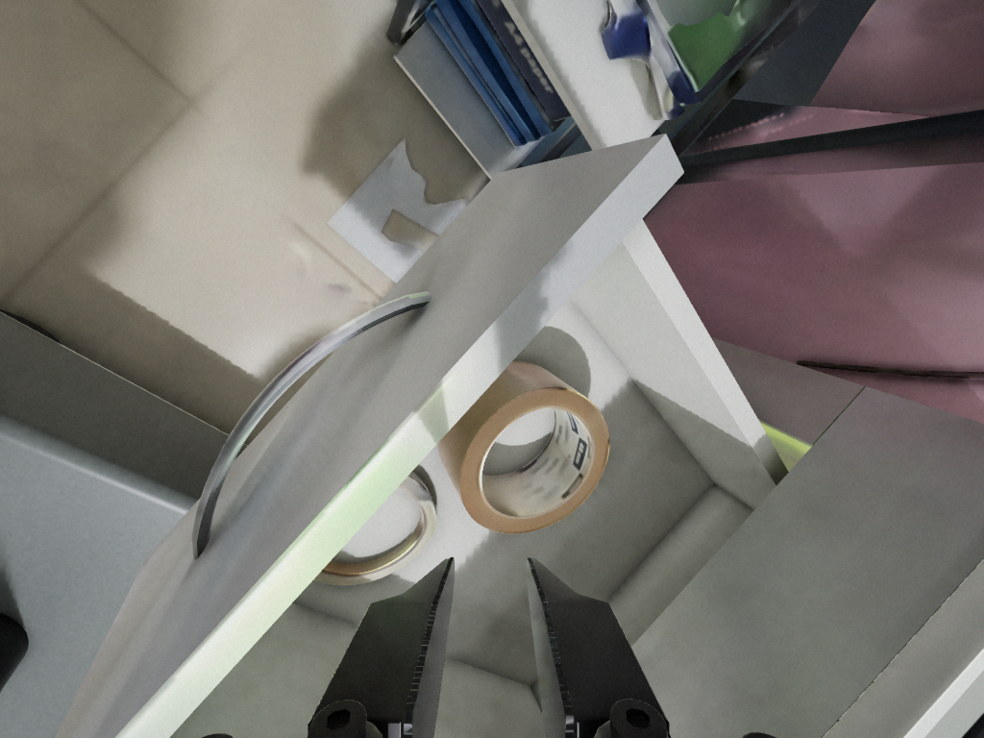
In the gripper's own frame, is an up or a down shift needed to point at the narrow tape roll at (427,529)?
down
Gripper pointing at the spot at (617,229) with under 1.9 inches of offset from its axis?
nope
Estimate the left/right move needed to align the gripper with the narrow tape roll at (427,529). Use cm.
4 centimeters to the left
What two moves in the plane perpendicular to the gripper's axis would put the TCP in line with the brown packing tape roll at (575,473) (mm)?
57 millimeters to the right / 16 millimeters down
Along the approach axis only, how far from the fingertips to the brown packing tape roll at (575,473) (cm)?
16 centimeters
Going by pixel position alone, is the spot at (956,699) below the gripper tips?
yep
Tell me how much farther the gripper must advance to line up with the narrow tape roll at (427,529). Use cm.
17 centimeters
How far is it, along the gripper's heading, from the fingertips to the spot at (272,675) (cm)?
11 centimeters
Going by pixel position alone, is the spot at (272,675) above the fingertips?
nope
